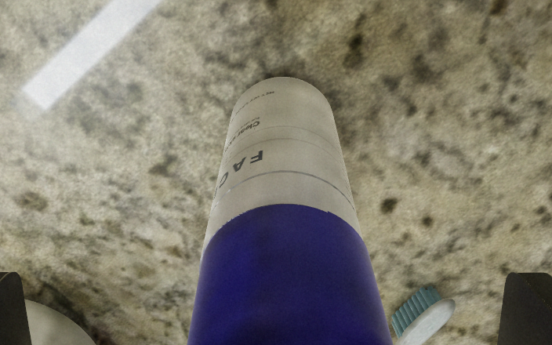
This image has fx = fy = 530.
Pixel column 527, row 1 is more remote from the camera than pixel column 377, row 297 by 76 mm.
The real-world distance between the blue toothbrush at column 423, row 306 and pixel column 377, row 297 is approximately 131 mm.
A straight line from pixel column 321, row 9 to pixel column 199, row 195 would be 81 mm long.
From where the picture was taken, pixel column 27, row 283 is about 218 mm away.
